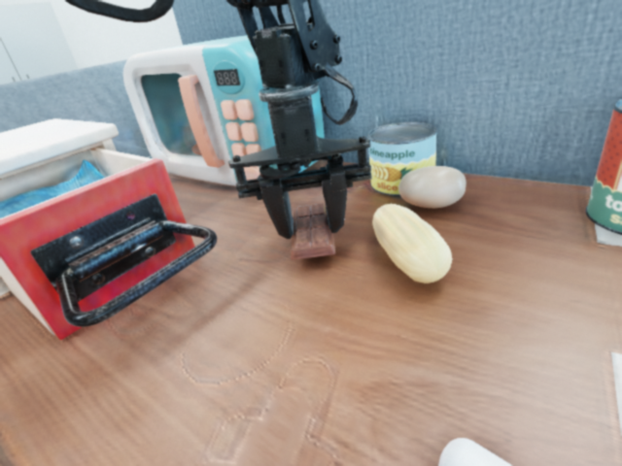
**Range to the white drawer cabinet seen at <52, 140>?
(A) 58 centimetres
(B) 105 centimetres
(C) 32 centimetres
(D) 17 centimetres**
(C) 32 centimetres

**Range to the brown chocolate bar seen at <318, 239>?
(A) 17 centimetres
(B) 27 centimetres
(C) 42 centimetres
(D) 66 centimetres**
(B) 27 centimetres

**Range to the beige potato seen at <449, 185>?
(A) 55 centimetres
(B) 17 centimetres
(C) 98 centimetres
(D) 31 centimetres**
(D) 31 centimetres

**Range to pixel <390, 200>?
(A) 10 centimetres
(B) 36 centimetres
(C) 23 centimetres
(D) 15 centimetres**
(B) 36 centimetres

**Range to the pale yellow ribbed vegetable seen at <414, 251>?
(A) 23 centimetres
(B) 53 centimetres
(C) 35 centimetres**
(A) 23 centimetres

